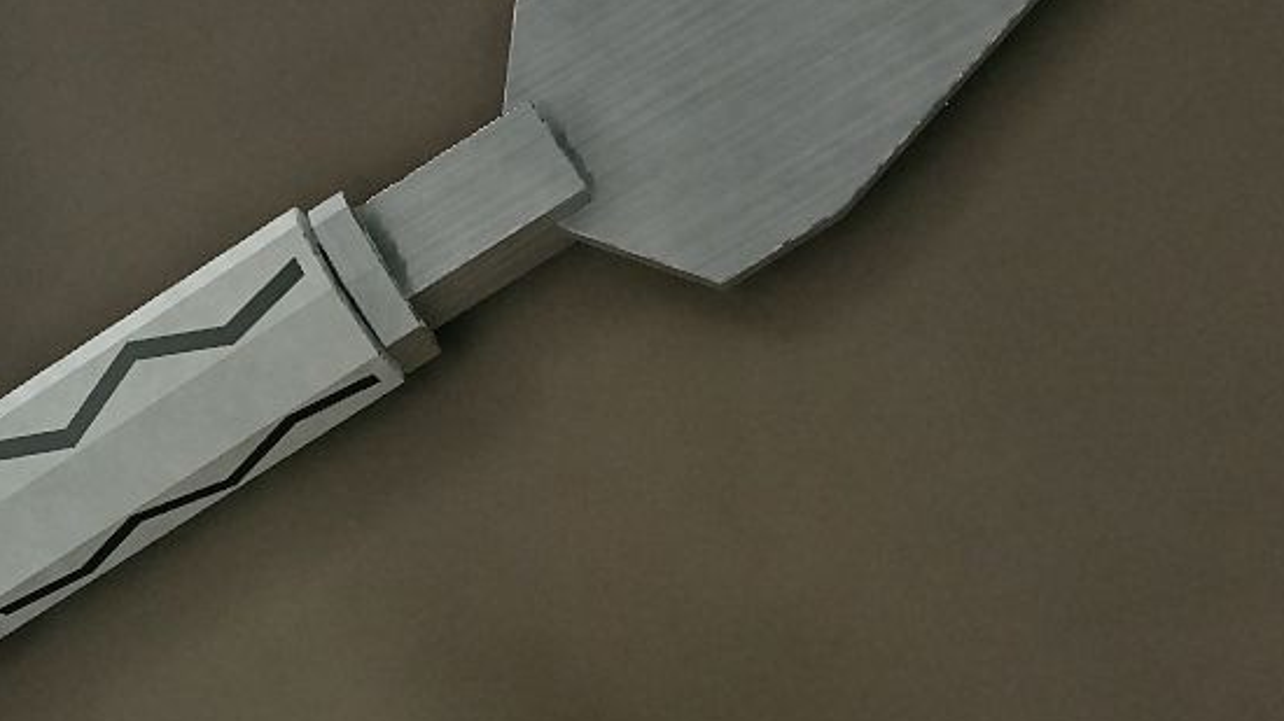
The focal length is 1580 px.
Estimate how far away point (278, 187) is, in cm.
24.1
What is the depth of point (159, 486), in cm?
21.0
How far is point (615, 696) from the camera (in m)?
0.208
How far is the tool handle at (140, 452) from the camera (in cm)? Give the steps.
Actual size ≈ 2.8 cm
Endpoints: (75, 350), (184, 521)
Size in pixels = √((184 - 75)² + (521 - 350)²) = 203 px
Depth = focal length × actual size / size in pixels = 1580 × 2.8 / 203 = 21.8 cm
